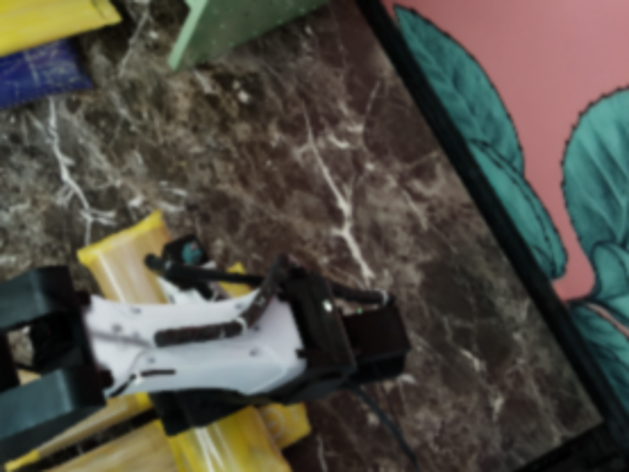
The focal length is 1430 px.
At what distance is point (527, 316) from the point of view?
1.426 metres

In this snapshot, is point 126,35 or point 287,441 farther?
point 126,35

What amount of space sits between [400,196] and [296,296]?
46.5 centimetres

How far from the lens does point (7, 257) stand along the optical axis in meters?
1.292

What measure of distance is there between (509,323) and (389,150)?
21.0cm

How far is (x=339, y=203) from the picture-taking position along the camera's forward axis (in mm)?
1414

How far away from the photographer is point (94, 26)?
4.468 feet

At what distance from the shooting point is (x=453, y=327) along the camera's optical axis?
1.398 m

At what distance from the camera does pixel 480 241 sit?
1443mm

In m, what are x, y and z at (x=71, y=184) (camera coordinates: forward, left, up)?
(1.338, 0.228, 0.048)

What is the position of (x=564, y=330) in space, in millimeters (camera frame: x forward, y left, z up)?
(1467, -253, -96)

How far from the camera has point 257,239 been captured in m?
1.373

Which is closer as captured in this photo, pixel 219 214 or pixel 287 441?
pixel 287 441

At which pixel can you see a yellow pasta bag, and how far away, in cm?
(53, 1), 135.8 cm

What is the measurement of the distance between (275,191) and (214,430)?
278 millimetres

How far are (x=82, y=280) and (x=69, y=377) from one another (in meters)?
0.486

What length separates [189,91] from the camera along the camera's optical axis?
1.413 m
